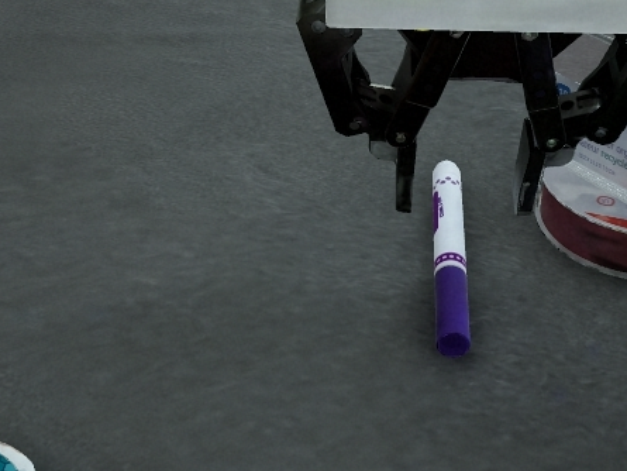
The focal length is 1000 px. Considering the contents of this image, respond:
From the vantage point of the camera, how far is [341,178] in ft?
1.729

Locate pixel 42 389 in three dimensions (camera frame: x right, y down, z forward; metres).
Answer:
(-0.106, 0.061, 0.398)

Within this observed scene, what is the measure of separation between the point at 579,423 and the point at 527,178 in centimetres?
10.1

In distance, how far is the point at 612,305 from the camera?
17.39 inches

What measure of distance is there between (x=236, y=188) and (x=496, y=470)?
216mm

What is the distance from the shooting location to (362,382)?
1.318ft

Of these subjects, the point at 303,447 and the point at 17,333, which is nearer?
the point at 303,447

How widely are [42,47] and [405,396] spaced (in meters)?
0.383

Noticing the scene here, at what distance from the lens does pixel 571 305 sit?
0.443 m

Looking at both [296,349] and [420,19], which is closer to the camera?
[420,19]

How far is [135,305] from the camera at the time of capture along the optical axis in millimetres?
440

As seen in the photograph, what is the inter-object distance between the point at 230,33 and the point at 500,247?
0.915 feet

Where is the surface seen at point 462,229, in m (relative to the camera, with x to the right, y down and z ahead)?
(0.071, -0.003, 0.471)

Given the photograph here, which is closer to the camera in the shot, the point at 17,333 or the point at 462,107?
the point at 17,333

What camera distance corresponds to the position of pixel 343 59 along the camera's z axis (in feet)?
1.210

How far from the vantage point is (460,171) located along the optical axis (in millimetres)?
533

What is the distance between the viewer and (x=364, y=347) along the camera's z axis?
1.376 ft
